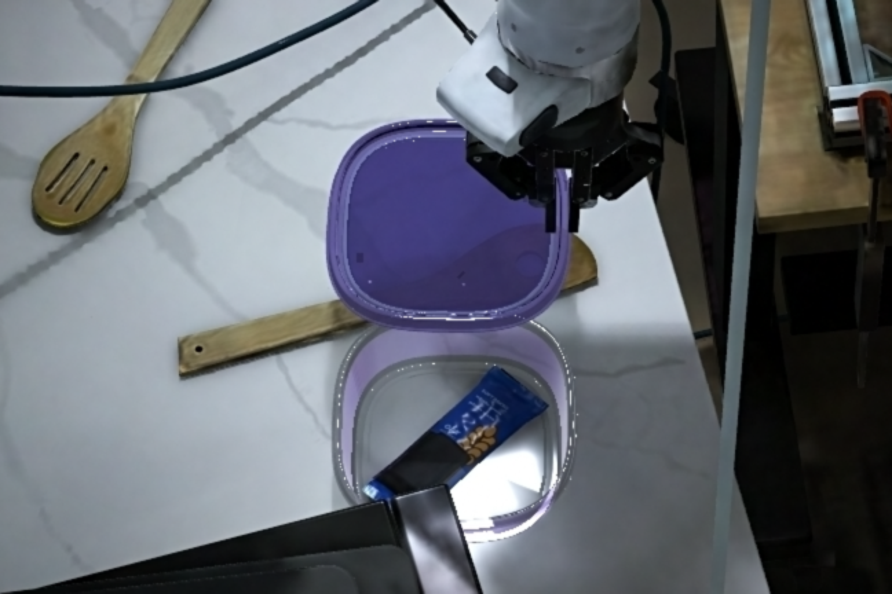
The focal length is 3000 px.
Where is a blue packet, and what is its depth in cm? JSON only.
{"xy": [492, 400], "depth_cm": 206.1}
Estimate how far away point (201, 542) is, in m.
2.026
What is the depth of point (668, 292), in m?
2.122
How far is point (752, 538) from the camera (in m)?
2.013
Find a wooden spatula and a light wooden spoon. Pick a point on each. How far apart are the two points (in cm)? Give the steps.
Wooden spatula: pixel (310, 319), depth ≈ 211.2 cm
Light wooden spoon: pixel (102, 147), depth ≈ 220.1 cm
Gap in the image plane ≈ 20.1 cm
Depth gap = 220.1 − 211.2 = 8.9 cm
Total distance = √(gap in the image plane² + depth gap²) = √(20.1² + 8.9²) = 22.0 cm
